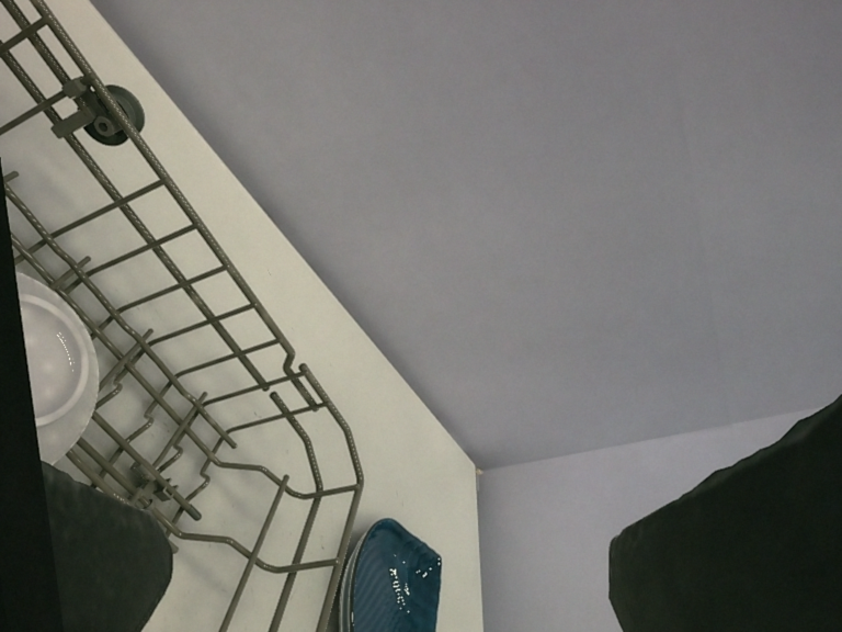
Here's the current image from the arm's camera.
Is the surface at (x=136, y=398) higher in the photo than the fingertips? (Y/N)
Y.

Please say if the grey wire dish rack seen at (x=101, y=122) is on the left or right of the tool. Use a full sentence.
Relative to my fingers, the grey wire dish rack seen at (x=101, y=122) is on my left.

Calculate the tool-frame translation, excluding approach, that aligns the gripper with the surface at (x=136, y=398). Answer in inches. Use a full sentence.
Move the gripper 7.0 inches to the left and 2.5 inches down.

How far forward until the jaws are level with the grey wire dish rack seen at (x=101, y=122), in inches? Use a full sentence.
Measured along the approach axis, the fingertips are short of the grey wire dish rack seen at (x=101, y=122) by 8.3 inches.

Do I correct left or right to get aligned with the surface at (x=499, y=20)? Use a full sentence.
Relative to the gripper, the surface at (x=499, y=20) is on the right.

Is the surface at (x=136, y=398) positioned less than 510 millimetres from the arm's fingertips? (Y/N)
Y

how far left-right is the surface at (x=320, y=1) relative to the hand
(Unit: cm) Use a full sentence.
Taken left-right from the claw, the surface at (x=320, y=1) is located 7.0 centimetres to the left.

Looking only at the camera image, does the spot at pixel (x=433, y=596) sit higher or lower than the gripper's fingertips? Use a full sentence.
The spot at pixel (x=433, y=596) is lower in the camera image.

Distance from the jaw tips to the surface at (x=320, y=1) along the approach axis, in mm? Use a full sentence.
The axial distance from the jaws to the surface at (x=320, y=1) is 381 millimetres.

